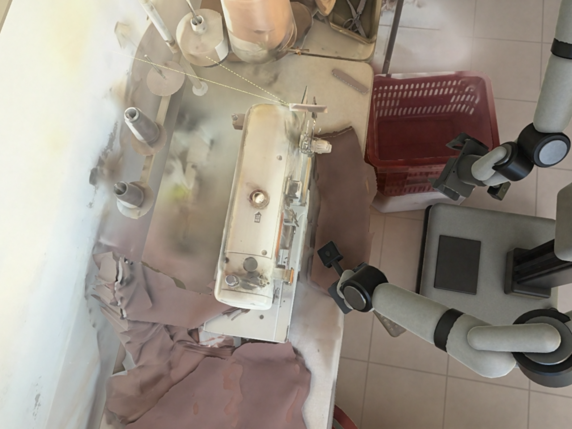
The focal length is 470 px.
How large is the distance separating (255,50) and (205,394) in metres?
0.769

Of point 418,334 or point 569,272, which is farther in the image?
point 569,272

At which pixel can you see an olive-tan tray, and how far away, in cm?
(369, 14), 131.4 cm

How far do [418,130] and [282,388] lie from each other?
1.396m

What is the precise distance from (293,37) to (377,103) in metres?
0.979

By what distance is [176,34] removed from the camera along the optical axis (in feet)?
3.454

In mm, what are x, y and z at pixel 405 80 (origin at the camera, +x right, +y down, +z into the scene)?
(467, -523, 1826)

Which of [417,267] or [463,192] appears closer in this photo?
[463,192]

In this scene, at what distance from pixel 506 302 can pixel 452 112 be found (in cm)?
83.0

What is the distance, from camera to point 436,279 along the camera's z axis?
1.694m

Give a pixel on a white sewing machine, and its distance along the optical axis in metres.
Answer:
(248,281), 0.810 metres

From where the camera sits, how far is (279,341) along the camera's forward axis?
1.005 m

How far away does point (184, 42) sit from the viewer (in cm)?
104.3

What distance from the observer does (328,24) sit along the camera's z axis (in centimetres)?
132.3

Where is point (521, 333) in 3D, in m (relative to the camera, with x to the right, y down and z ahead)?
(0.299, 0.151, 0.593)

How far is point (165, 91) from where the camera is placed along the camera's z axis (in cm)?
108.8

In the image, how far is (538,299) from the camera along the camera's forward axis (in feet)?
5.325

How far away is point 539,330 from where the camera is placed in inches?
22.91

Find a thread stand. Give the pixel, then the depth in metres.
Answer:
[162,77], 1.081 metres

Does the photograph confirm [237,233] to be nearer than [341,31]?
Yes
